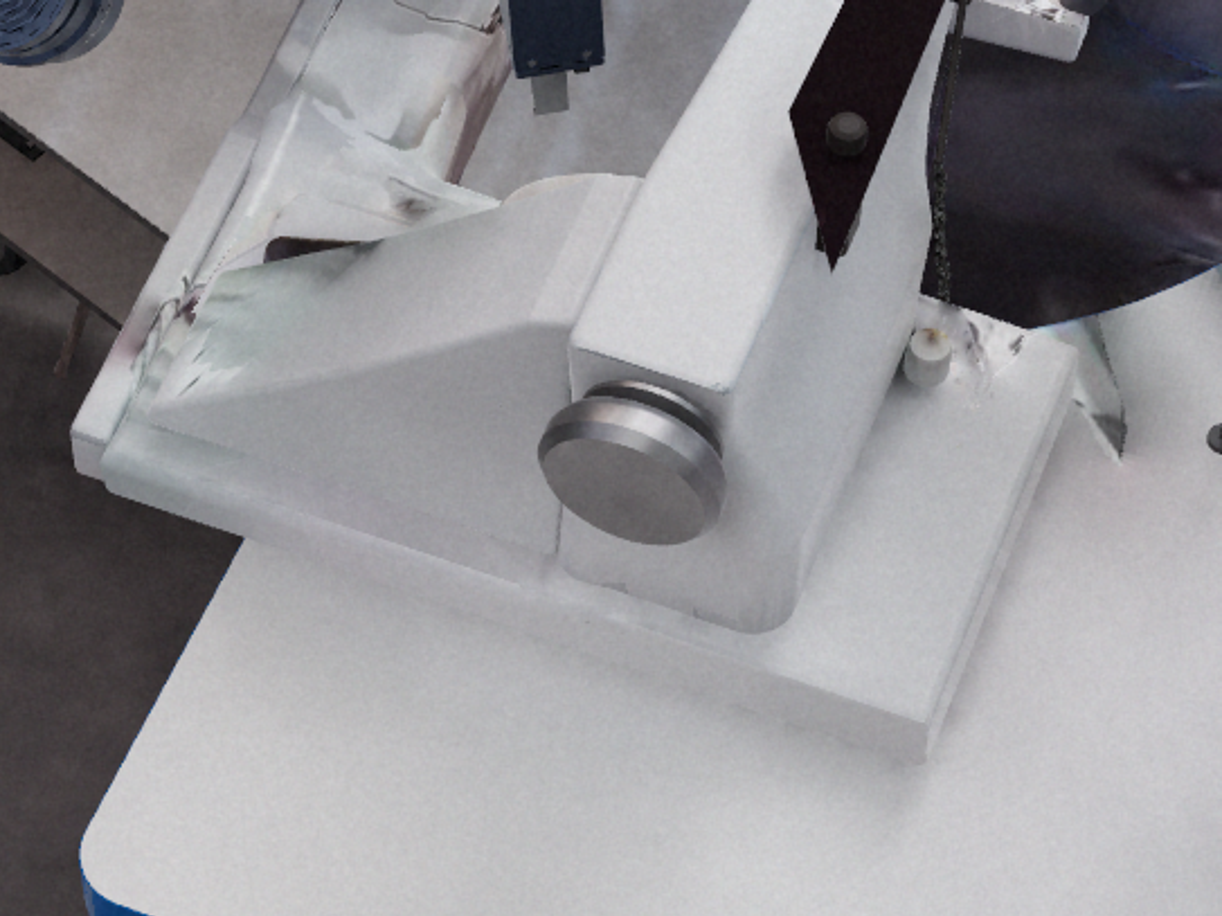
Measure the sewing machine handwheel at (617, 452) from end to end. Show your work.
Physical size ≈ 8.4 cm
Endpoints: (551, 419), (724, 505)
Apparent size = sqrt((724 - 551)^2 + (505 - 419)^2) = 193 px
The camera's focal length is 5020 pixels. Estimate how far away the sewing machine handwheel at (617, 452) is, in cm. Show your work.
Distance = focal length * physical size / apparent size = 5020 * 8.4 / 193 = 218.5 cm
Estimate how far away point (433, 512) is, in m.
2.388
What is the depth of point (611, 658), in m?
2.401
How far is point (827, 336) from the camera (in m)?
2.305
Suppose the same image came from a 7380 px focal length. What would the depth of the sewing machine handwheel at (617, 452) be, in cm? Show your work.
Distance = focal length * physical size / apparent size = 7380 * 8.4 / 193 = 321.2 cm
